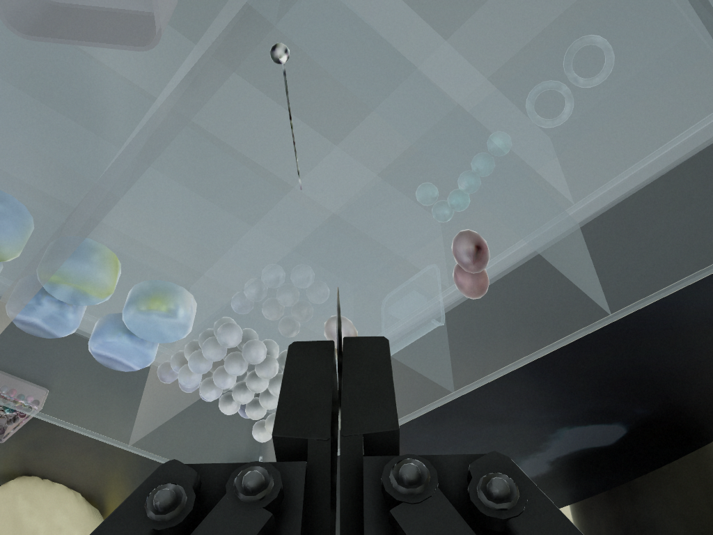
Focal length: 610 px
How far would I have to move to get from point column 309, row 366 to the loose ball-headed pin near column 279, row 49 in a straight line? I get 7.4 cm.
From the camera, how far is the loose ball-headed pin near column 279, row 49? Roughly 13.2 cm.
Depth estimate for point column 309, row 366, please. I'd say 9.3 cm.
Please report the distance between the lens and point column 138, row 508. 7.1 cm.
